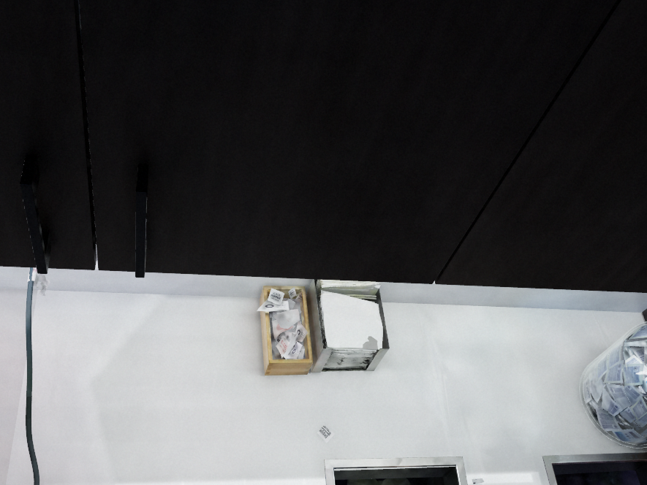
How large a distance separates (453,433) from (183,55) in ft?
3.664

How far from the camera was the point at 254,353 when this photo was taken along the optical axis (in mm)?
1482

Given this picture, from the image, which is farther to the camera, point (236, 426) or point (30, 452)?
point (236, 426)

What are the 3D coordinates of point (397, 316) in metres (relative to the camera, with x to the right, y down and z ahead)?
(0.167, 0.167, 1.608)

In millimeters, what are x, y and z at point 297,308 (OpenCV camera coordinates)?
(-56, 141, 1521)

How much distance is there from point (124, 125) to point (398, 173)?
271 mm

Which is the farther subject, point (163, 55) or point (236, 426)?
point (236, 426)

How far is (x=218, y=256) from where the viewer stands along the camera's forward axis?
829 mm

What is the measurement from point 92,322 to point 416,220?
34.62 inches

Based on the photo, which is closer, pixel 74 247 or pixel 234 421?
pixel 74 247

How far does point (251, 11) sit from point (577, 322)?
4.555 feet

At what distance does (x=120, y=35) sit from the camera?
560 mm

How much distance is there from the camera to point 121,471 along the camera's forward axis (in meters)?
1.296

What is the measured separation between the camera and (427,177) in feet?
2.421

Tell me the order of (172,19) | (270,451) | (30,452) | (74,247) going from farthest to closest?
(270,451) → (30,452) → (74,247) → (172,19)

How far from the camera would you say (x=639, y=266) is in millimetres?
930

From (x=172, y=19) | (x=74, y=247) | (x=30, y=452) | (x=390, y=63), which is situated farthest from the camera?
(x=30, y=452)

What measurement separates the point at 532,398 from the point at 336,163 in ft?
3.455

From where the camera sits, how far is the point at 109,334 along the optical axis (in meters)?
1.439

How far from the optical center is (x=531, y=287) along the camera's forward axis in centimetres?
95.3

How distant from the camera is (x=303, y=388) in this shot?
1.461 m

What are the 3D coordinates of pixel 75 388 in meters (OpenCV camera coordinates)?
(-0.469, 0.276, 1.363)

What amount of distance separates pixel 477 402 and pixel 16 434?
0.913 m
